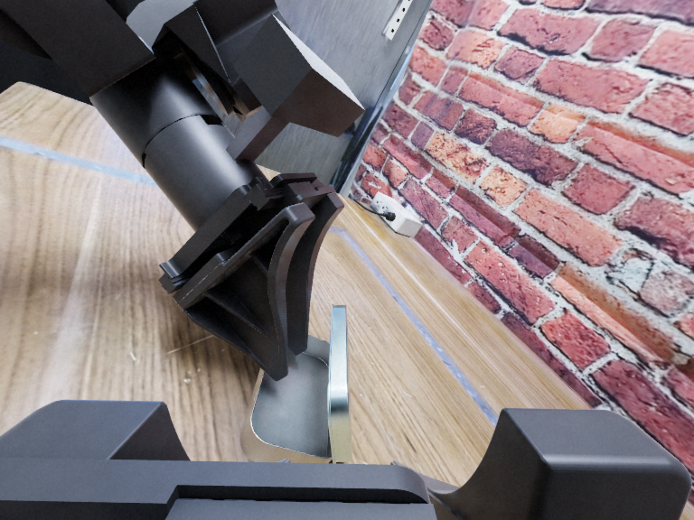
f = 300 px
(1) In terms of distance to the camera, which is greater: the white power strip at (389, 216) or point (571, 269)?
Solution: The white power strip at (389, 216)
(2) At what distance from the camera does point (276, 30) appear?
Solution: 4.4 in
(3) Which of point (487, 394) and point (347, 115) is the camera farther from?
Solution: Point (487, 394)
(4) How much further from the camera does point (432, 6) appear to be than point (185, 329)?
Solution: 22.4 in
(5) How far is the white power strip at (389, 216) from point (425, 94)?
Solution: 15.0 in
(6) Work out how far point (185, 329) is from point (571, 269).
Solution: 23.0 in
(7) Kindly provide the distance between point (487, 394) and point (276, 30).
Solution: 15.5 in
